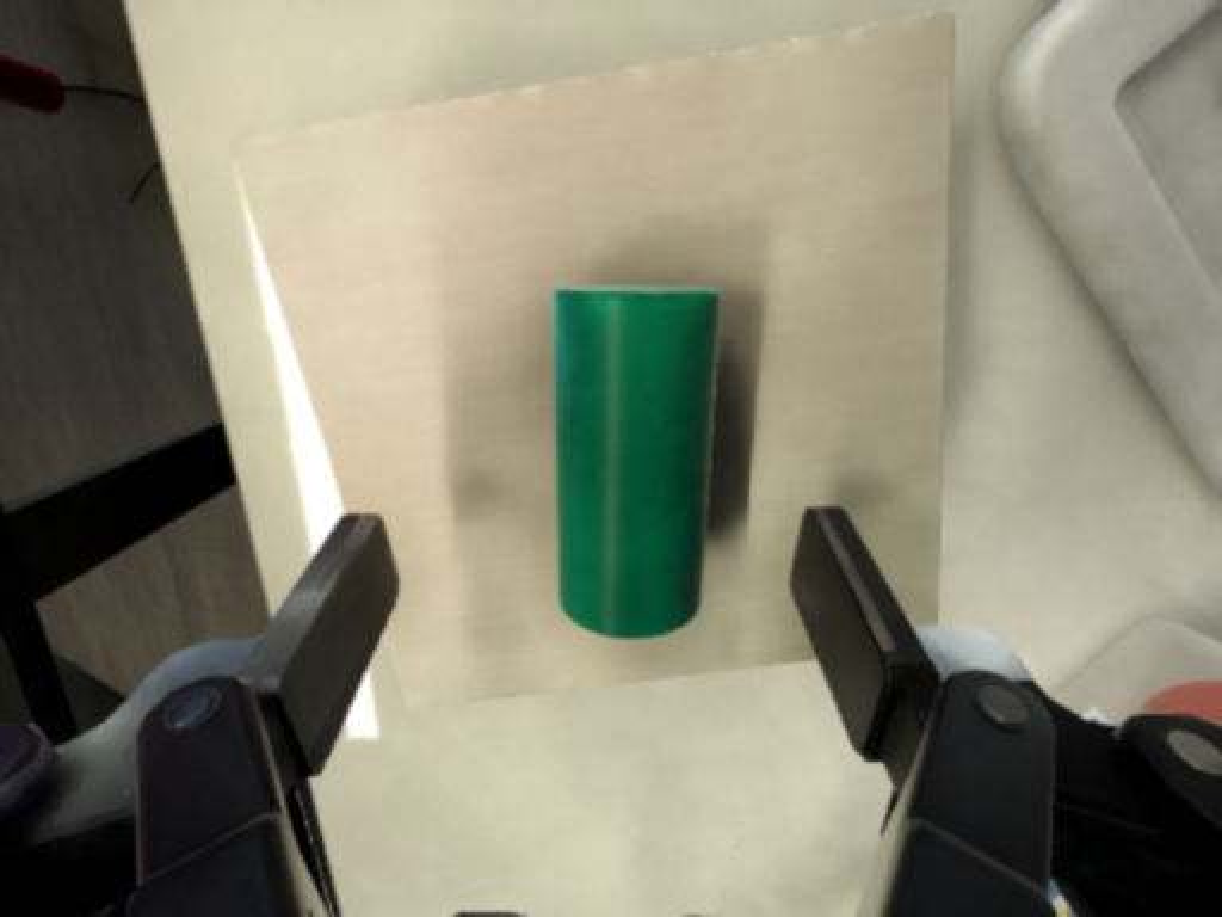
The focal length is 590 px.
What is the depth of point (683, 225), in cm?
11.2
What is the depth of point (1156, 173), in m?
0.16
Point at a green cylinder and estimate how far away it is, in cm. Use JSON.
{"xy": [655, 399], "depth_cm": 9.3}
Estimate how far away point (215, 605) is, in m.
1.20
